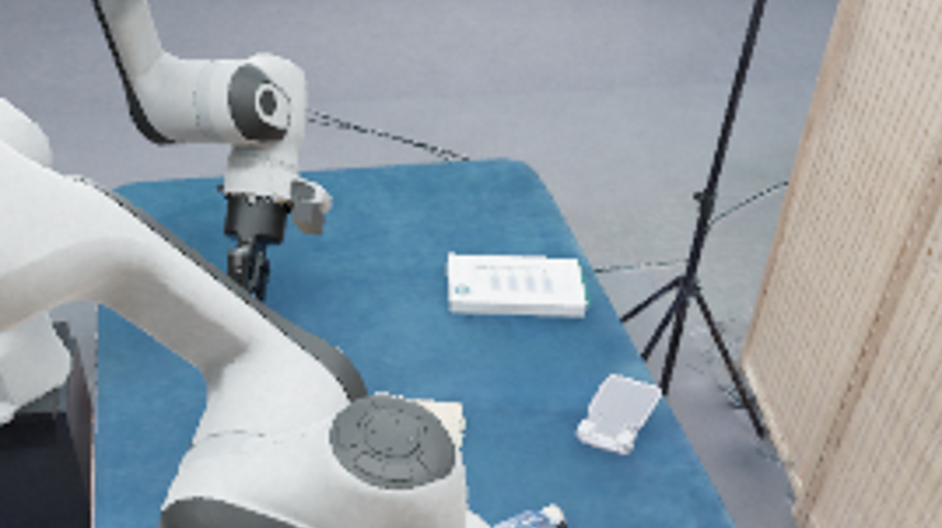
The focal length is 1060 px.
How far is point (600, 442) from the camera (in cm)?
129.4
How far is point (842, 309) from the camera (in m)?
2.025
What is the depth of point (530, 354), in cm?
142.0
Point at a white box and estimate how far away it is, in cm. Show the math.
Location: (520, 291)
Endpoints: (449, 283), (588, 288)
Size in pixels = √((588 − 449)² + (288 − 283)²) = 139 px
Actual size ≈ 19.9 cm
Distance from the camera = focal length × actual size ÷ size in pixels = 1060 × 19.9 ÷ 139 = 151.8 cm
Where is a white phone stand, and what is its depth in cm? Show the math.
Location: (621, 400)
Endpoints: (599, 447), (636, 381)
Size in pixels = √((636 − 599)² + (447 − 381)²) = 76 px
Actual size ≈ 9.3 cm
Distance from the camera = focal length × actual size ÷ size in pixels = 1060 × 9.3 ÷ 76 = 129.7 cm
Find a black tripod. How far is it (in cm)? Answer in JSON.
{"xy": [688, 284], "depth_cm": 221.4}
